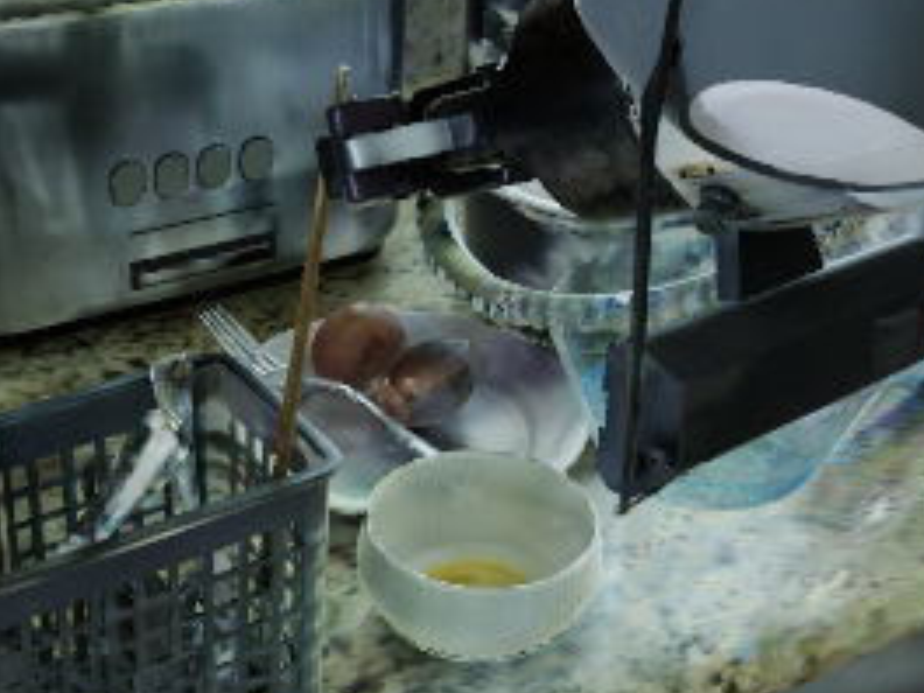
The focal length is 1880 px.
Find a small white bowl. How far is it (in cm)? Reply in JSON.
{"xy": [505, 565], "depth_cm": 86.7}
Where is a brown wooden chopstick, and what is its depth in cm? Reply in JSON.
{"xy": [299, 362], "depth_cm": 67.3}
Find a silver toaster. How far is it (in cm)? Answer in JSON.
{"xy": [131, 145], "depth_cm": 97.4}
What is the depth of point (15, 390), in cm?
97.3
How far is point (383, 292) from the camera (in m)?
1.097
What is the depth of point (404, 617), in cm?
79.8
